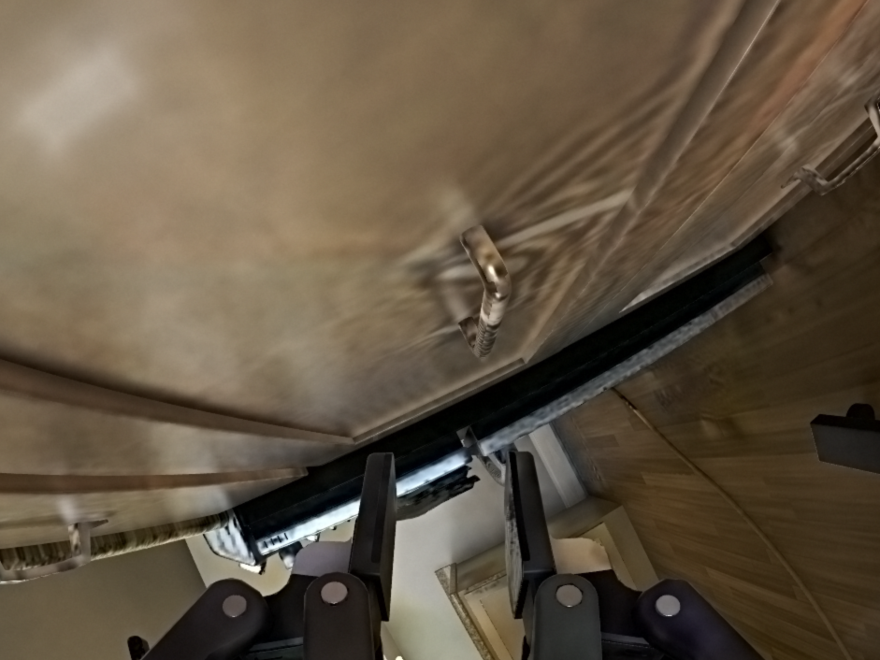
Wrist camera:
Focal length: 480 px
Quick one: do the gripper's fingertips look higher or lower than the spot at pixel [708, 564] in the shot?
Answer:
higher
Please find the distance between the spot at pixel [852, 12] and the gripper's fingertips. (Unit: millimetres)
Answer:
178 mm
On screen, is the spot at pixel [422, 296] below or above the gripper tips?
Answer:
above
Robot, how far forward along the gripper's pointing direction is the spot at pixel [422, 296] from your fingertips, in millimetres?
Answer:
66 mm
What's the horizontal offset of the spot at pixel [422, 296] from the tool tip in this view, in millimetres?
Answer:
left: 10 mm
